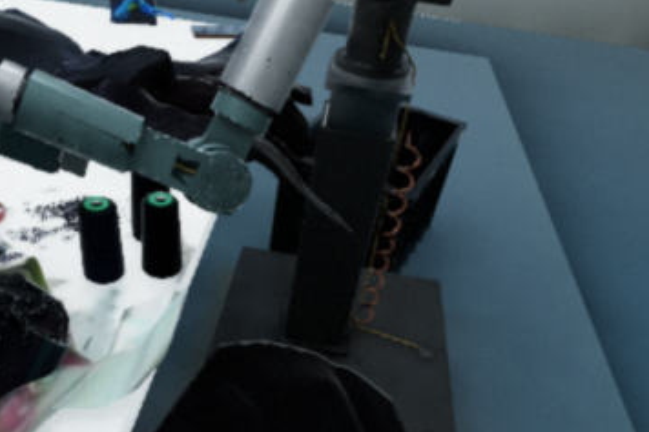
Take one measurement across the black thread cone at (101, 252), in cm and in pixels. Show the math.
Physical size ≈ 11.4 cm
Opposite edges: (96, 197), (105, 284)
Apparent size = √((105 − 96)² + (284 − 197)²) = 87 px
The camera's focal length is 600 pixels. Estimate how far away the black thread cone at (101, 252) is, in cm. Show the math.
Depth = focal length × physical size / apparent size = 600 × 11.4 / 87 = 78.6 cm
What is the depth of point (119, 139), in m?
0.505
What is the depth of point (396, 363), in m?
1.395
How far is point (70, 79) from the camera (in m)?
1.087
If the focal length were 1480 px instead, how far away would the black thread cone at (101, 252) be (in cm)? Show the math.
Depth = focal length × physical size / apparent size = 1480 × 11.4 / 87 = 193.9 cm
